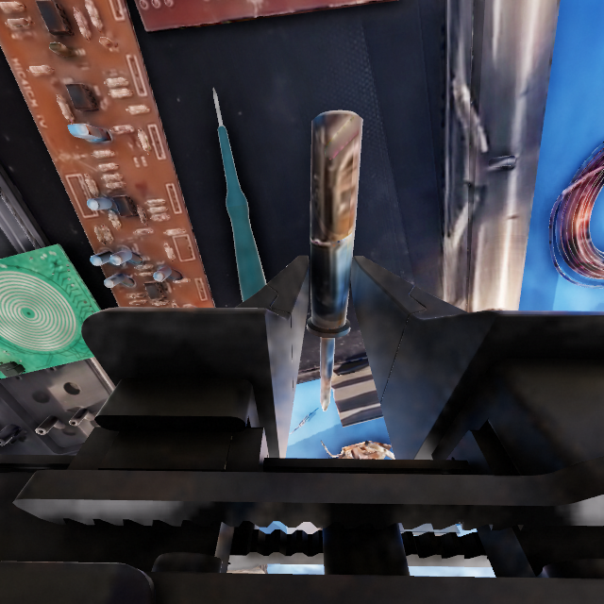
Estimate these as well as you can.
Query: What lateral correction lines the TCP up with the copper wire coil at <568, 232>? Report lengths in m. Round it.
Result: Just about 0.16 m right.
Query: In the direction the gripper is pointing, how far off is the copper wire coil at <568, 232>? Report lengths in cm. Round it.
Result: Close to 6 cm.
